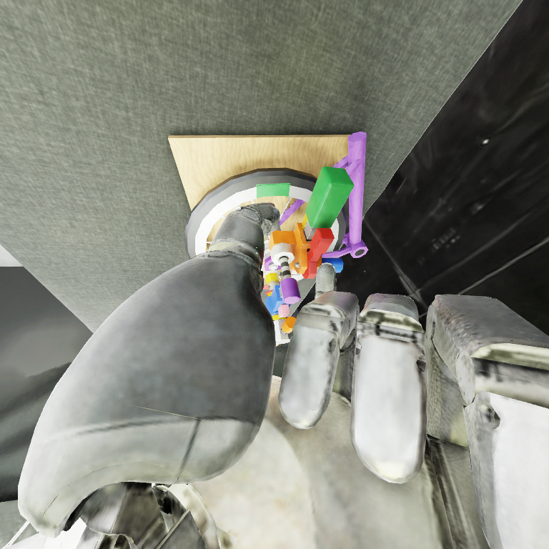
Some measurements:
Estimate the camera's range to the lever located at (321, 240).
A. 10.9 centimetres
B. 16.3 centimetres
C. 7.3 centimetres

B.

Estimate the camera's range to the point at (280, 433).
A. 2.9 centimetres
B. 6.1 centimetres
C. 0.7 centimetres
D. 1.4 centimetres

B.

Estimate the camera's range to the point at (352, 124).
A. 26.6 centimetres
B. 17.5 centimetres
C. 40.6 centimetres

A.

